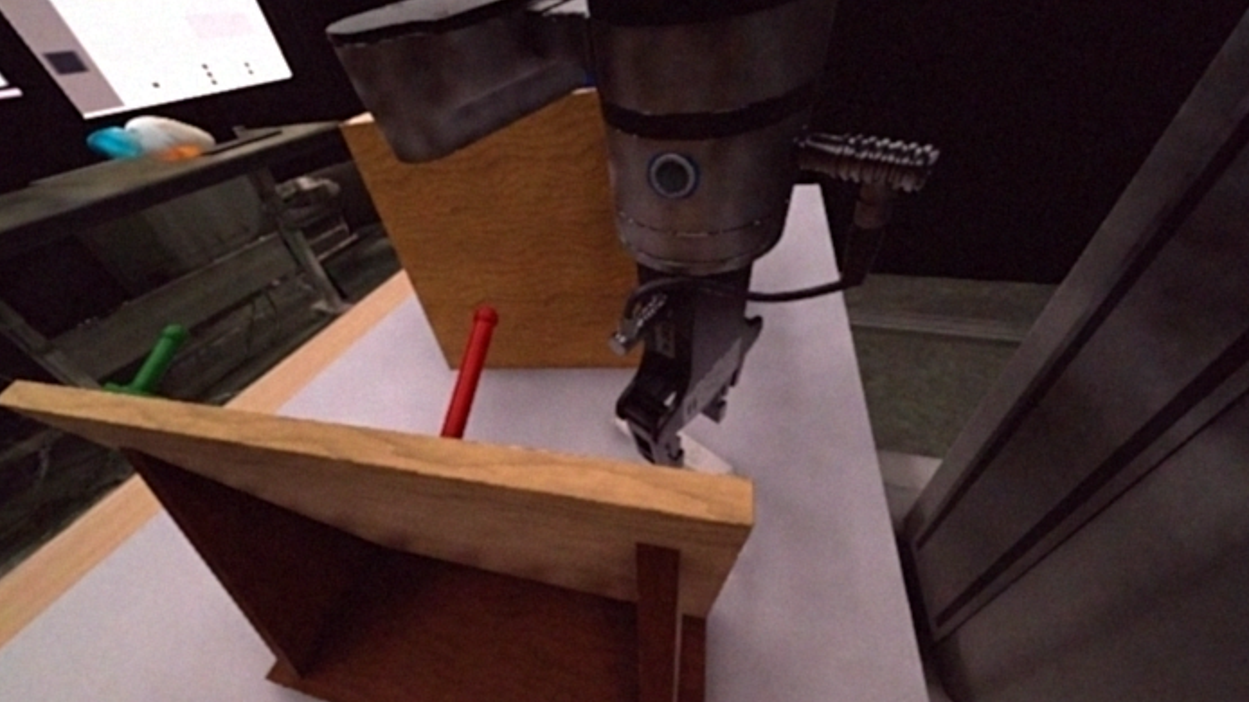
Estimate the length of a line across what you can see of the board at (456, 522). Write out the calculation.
Real size ≈ 23.2 cm
Endpoints: (96, 390), (708, 615)
Size in pixels = √((708 - 96)² + (615 - 390)²) = 652 px
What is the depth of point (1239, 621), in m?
0.214
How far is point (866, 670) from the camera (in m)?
0.194
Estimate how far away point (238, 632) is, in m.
0.244
